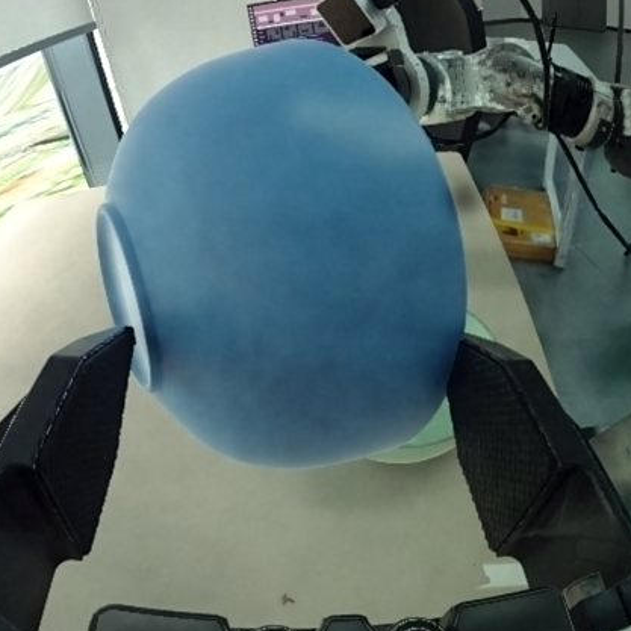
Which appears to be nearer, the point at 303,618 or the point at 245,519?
the point at 303,618

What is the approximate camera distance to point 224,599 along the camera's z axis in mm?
235

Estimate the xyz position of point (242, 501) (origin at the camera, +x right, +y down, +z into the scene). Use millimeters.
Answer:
(-45, 123, 286)

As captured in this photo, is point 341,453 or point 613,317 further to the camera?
point 613,317

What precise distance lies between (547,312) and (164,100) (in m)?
1.596

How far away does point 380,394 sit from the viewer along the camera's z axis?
95 millimetres

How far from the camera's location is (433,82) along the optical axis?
1.002ft

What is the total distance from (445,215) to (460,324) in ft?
0.076

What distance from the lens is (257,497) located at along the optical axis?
28.8cm

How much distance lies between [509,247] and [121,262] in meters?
1.760

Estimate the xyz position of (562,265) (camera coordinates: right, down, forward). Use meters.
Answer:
(0.961, -0.183, 1.625)

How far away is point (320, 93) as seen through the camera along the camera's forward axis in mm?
88

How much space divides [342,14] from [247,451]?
0.996 feet

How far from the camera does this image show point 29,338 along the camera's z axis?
0.434 meters

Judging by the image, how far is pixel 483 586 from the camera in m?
0.226

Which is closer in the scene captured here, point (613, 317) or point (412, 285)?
point (412, 285)

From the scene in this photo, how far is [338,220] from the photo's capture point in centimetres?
8.2
